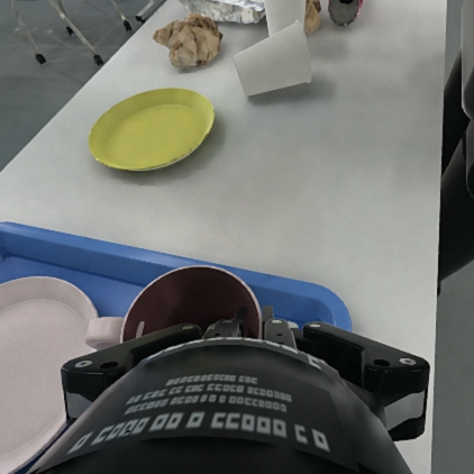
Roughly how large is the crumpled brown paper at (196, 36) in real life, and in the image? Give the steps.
Physical size ≈ 10.8 cm
Opposite edges: (168, 57), (215, 22)
Apparent size = √((215 − 168)² + (57 − 22)²) = 59 px
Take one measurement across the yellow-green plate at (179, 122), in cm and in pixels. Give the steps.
Physical size ≈ 18.2 cm
Opposite edges: (88, 145), (214, 114)
Apparent size = √((214 − 88)² + (145 − 114)²) = 130 px
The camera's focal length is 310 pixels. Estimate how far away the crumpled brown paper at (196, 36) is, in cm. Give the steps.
Distance = focal length × physical size ÷ apparent size = 310 × 10.8 ÷ 59 = 56.7 cm
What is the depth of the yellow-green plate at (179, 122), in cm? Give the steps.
Distance = focal length × physical size ÷ apparent size = 310 × 18.2 ÷ 130 = 43.4 cm
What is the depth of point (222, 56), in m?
0.563
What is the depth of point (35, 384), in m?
0.278
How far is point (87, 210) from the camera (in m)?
0.399
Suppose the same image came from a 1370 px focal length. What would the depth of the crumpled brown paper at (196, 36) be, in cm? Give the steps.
Distance = focal length × physical size ÷ apparent size = 1370 × 10.8 ÷ 59 = 250.8 cm
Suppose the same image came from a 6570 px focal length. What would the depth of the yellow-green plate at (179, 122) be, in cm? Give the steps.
Distance = focal length × physical size ÷ apparent size = 6570 × 18.2 ÷ 130 = 919.8 cm
